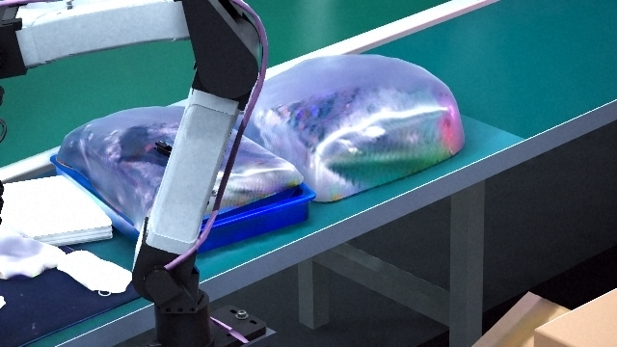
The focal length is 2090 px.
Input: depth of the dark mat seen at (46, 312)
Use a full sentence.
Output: The dark mat seen at (46, 312) sits 2.49 m from the camera.
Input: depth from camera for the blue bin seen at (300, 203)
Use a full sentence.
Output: The depth of the blue bin seen at (300, 203) is 2.68 m.
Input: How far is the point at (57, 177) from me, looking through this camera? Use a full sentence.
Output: The point at (57, 177) appears at a camera distance of 2.78 m.
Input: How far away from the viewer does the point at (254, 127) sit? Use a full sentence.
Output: Along the camera's viewing axis, the point at (254, 127) is 2.84 m out.
